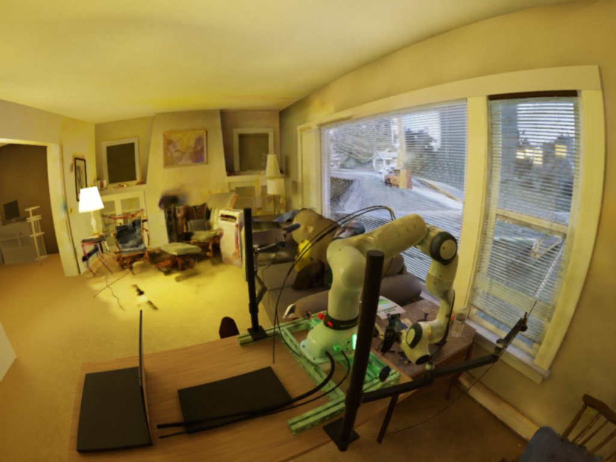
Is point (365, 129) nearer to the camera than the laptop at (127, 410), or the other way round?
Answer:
the laptop at (127, 410)
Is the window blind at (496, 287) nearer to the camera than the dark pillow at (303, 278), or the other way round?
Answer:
the window blind
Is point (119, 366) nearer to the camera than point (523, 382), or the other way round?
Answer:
point (119, 366)
